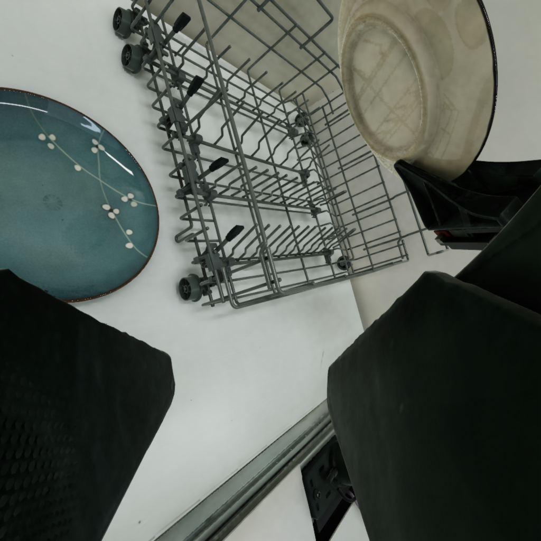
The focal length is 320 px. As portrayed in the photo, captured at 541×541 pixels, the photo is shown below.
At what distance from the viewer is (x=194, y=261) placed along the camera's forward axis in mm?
384

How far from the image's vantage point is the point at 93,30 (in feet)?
1.38

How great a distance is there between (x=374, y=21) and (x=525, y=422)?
12.98 inches

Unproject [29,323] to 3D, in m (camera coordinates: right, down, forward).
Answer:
(-0.030, 0.007, 0.039)

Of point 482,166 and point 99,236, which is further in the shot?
point 99,236

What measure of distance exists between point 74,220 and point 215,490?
36.2 cm

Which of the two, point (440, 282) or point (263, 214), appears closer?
point (440, 282)

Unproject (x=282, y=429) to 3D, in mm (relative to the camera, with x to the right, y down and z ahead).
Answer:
(19, 252, 500)

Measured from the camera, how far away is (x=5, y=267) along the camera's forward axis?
0.27 meters

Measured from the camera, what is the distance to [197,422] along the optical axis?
1.279 feet

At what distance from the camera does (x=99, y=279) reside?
0.33 metres

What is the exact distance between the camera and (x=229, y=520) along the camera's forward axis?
1.328 ft

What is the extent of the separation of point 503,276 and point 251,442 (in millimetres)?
485

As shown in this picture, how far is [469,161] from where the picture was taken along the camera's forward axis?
272 mm

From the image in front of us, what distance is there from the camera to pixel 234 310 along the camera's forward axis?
48.6 centimetres

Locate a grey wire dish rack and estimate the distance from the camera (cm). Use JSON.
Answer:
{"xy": [188, 167], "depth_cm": 37.4}

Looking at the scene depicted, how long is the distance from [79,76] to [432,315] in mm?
496

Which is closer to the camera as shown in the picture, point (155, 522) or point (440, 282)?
point (440, 282)
